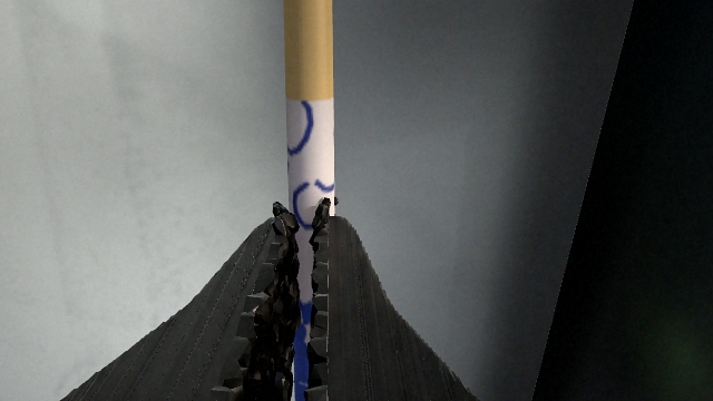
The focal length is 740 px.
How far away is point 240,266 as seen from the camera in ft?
0.300

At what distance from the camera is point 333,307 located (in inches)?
3.19

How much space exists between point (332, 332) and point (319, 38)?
0.047 metres

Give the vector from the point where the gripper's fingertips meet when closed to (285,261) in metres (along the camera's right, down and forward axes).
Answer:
(-0.002, 0.002, -0.020)

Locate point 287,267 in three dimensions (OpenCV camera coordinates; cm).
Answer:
(-0.9, 0.9, 10.1)

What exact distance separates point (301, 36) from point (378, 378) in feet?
0.182

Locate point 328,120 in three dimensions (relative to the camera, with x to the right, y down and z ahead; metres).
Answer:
(-0.004, -0.012, 0.110)

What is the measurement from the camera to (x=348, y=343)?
0.073m

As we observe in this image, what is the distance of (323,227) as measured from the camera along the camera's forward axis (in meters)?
0.101

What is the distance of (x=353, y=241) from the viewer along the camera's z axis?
100 millimetres

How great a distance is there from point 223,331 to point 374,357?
16 mm

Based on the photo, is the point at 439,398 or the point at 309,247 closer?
the point at 439,398

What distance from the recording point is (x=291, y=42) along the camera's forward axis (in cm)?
10.6

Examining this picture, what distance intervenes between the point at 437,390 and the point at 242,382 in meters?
0.018

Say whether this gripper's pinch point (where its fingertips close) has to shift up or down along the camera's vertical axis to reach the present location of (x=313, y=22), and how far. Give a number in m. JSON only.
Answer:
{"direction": "up", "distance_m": 0.031}

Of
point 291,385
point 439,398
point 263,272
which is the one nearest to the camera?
point 439,398

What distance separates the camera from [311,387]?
68 mm

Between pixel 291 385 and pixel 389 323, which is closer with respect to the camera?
pixel 389 323

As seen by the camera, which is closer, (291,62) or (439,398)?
(439,398)

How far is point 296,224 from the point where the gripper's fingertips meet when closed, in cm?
1.2

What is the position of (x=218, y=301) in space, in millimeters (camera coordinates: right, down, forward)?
(-15, 11, 82)

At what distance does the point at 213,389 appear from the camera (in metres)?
0.064

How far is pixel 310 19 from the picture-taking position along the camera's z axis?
0.341 feet

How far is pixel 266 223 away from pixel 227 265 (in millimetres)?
16

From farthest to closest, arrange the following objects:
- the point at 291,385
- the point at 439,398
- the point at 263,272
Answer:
1. the point at 291,385
2. the point at 263,272
3. the point at 439,398
